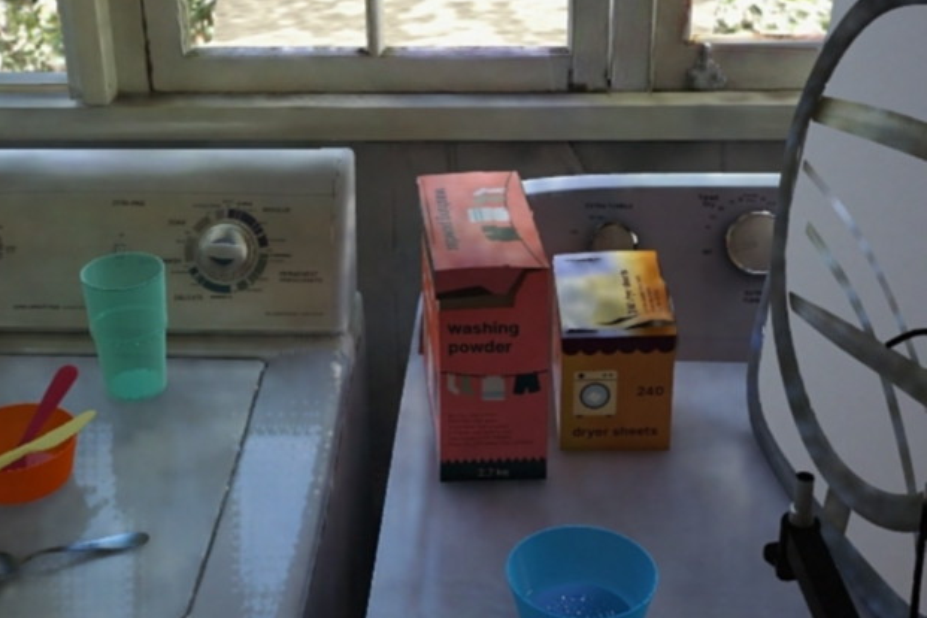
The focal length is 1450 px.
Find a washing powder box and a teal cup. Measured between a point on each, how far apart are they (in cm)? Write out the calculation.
Washing powder box: at (509, 288), depth ≈ 128.0 cm
Teal cup: at (136, 341), depth ≈ 148.1 cm
Gap across the image ≈ 36.6 cm
Depth gap = 148.1 − 128.0 = 20.1 cm
Total distance = √(gap across the image² + depth gap²) = √(36.6² + 20.1²) = 41.8 cm
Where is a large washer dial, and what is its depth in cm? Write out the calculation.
Pixel: (215, 241)
Edge pixels: (225, 223), (225, 280)
Apparent size = 280 − 223 = 57 px
Actual size ≈ 6.3 cm
Distance from the camera = focal length × actual size ÷ apparent size = 1450 × 6.3 ÷ 57 = 160.3 cm
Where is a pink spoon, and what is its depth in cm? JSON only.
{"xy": [67, 375], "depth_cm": 144.1}
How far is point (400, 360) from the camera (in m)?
1.97
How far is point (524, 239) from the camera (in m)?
1.32
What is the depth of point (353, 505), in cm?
161.5
